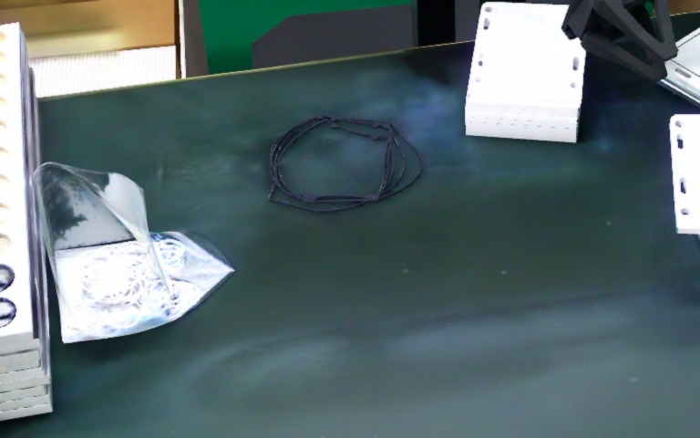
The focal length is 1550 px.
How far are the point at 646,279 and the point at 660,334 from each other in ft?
0.205

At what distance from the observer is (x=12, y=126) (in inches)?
53.20

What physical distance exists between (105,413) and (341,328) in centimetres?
20.8

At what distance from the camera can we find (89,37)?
2165 millimetres

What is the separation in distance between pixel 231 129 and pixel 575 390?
1.475 feet

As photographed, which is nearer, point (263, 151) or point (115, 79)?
point (263, 151)

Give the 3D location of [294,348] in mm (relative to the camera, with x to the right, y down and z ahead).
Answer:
(-46, 108, 1293)

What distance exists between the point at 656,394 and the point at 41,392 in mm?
491

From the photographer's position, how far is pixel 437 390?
1.252m

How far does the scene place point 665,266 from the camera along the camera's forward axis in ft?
4.381

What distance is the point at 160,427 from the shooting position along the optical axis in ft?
4.072

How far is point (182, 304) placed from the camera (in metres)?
1.327

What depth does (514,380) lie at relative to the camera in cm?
125.5

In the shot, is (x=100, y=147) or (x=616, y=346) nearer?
(x=616, y=346)

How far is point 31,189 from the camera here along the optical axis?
1320mm

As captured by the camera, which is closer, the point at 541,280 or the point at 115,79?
the point at 541,280

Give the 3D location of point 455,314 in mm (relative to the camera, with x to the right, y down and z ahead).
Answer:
(89, 80, 1310)
